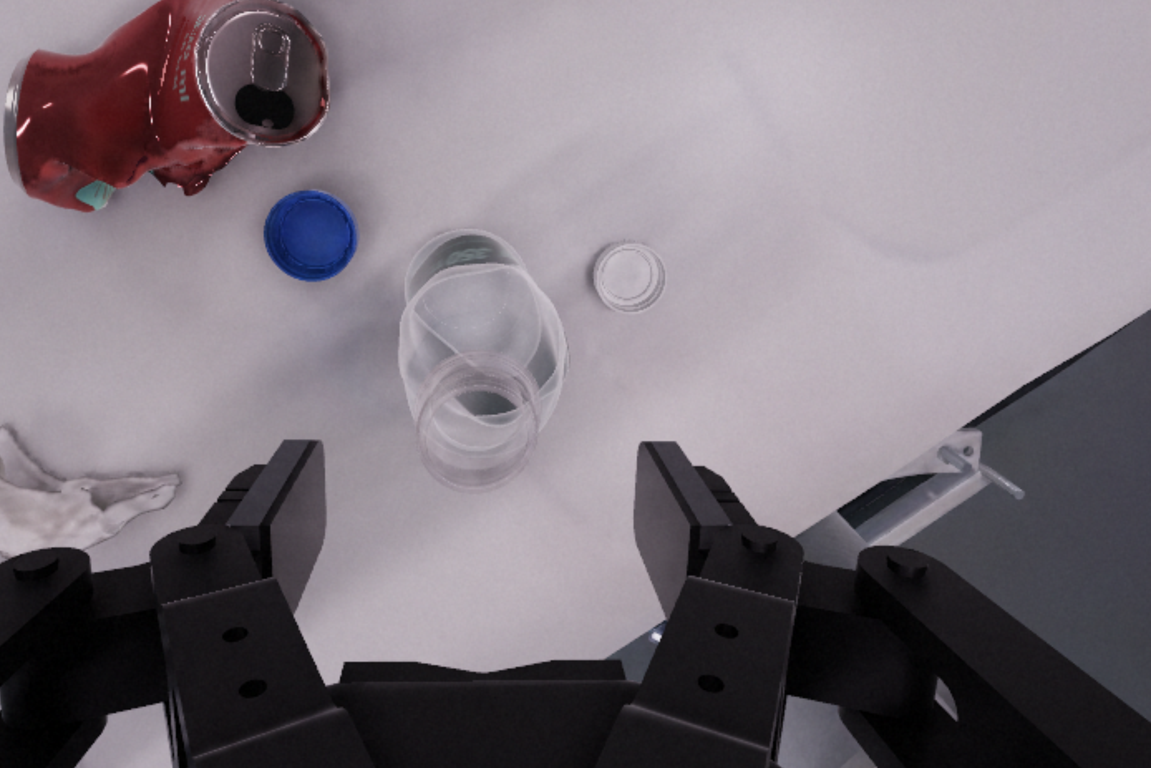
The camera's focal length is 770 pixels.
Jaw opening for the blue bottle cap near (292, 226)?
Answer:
Roughly 4.0 centimeters
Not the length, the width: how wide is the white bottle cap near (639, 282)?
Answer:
Roughly 3.2 centimeters
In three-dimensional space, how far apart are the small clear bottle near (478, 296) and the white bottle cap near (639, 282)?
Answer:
Roughly 15.4 centimeters
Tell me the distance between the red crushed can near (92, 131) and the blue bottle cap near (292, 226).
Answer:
Roughly 8.5 centimeters
